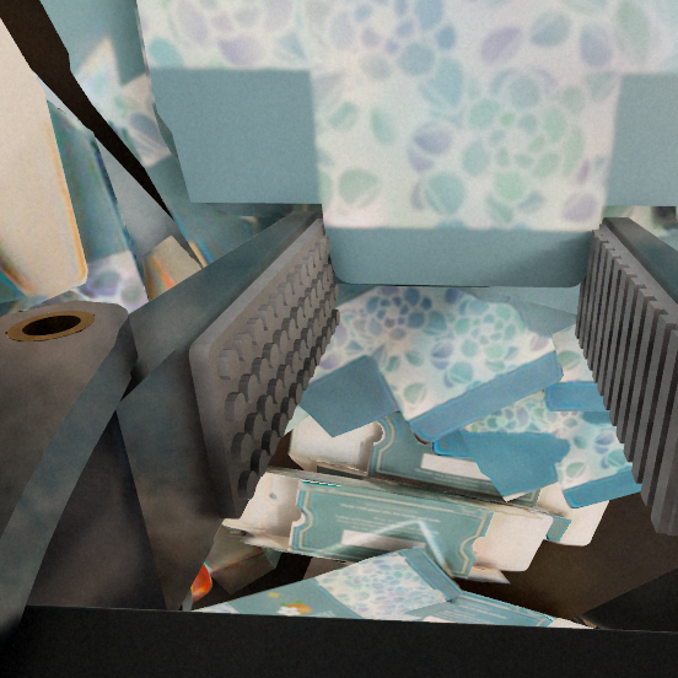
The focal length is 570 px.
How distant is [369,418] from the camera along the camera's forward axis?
16.5 cm

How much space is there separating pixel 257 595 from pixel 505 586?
123mm

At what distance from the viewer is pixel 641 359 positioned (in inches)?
2.52

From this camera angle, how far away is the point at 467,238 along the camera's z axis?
0.10 m

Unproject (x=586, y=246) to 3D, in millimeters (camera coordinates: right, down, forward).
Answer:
(43, -16, 93)

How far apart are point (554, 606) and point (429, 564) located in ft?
0.34

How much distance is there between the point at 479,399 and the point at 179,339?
0.394 feet

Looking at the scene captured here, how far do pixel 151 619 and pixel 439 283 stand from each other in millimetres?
80

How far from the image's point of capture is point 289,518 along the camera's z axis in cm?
27.4

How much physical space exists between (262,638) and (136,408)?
2.7 cm

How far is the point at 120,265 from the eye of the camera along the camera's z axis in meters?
0.16

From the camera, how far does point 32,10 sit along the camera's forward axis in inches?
8.48

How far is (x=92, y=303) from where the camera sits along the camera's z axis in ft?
0.18

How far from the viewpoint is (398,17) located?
0.08 m

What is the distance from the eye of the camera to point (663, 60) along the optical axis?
0.257ft

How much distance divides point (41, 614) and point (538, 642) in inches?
0.92

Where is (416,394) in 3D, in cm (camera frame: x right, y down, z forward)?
(2.4, 1.6, 16.2)

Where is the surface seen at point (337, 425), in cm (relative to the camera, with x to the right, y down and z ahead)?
(0.1, 2.4, 16.5)
